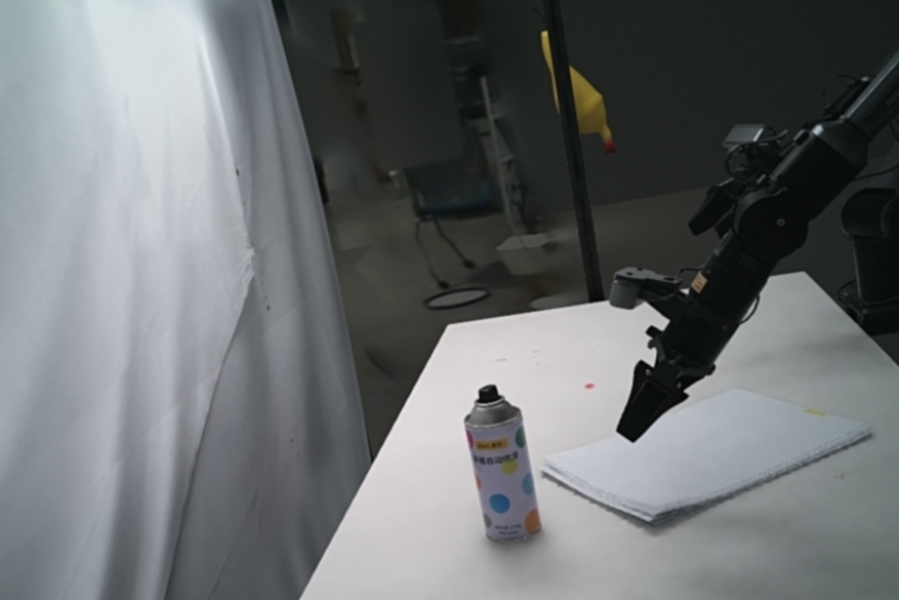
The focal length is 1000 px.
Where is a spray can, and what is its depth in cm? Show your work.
Position in the image: (511, 494)
Opposite edges: (486, 385), (517, 543)
Size in the image = sqrt((517 - 486)**2 + (543 - 385)**2) = 161 px
Actual size ~ 16.7 cm
Depth = focal length * actual size / size in the image = 1000 * 16.7 / 161 = 103.7 cm
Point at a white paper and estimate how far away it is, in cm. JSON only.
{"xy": [619, 470], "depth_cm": 113.2}
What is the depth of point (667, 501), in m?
1.020
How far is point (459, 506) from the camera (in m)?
1.141
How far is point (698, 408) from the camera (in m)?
1.264
